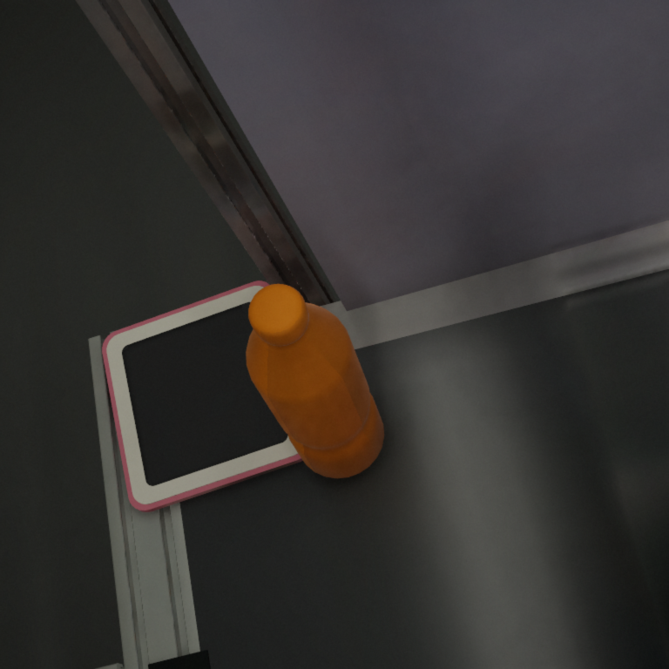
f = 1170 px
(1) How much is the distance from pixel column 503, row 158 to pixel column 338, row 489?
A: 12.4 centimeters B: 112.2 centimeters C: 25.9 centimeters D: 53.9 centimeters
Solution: C: 25.9 centimeters
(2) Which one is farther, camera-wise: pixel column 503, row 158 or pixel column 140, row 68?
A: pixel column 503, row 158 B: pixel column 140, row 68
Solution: A: pixel column 503, row 158
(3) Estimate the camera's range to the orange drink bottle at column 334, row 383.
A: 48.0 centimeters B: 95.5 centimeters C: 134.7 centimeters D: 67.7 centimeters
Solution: D: 67.7 centimeters
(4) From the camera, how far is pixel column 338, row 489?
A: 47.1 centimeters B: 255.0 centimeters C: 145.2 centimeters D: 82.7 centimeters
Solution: D: 82.7 centimeters
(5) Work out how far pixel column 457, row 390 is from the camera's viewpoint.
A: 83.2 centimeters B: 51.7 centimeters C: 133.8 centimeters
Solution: A: 83.2 centimeters
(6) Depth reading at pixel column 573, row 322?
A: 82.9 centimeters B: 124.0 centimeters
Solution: A: 82.9 centimeters
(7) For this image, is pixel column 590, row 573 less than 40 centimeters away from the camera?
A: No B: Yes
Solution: A: No
